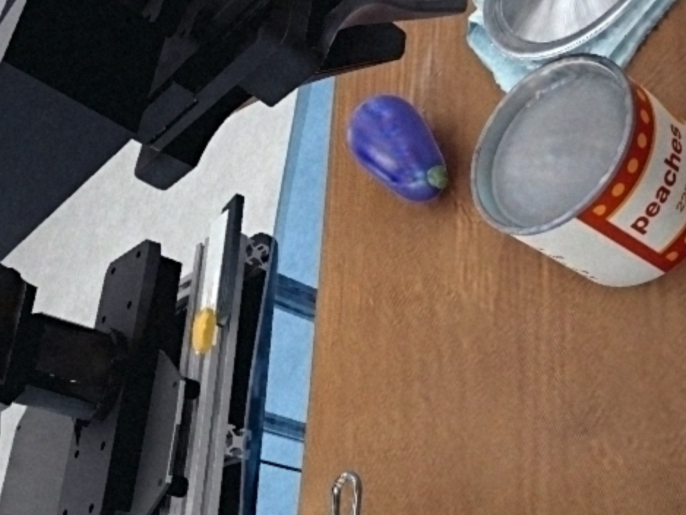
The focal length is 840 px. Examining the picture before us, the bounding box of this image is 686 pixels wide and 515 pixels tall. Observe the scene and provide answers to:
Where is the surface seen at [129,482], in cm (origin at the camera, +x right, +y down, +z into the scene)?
(-13.6, 14.4, 52.2)

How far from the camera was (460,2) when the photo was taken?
0.944 ft

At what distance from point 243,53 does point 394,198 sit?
10.10 inches

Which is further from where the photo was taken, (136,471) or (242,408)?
(242,408)

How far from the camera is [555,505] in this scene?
0.997ft

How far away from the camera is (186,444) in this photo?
0.53 meters

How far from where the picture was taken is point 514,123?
1.043ft

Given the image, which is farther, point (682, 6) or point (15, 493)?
point (15, 493)

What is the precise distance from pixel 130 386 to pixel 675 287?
36.0 cm

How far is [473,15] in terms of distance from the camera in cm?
43.0

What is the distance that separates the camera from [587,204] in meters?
0.27

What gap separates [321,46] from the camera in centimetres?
19.7

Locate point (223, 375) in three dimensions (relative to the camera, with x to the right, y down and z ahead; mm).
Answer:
(-80, 78, 551)

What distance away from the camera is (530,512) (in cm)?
31.1

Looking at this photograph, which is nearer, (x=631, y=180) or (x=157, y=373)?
(x=631, y=180)

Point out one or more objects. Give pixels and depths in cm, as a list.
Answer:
- purple eggplant (408, 164): 39.8 cm

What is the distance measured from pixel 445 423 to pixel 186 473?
0.729 ft
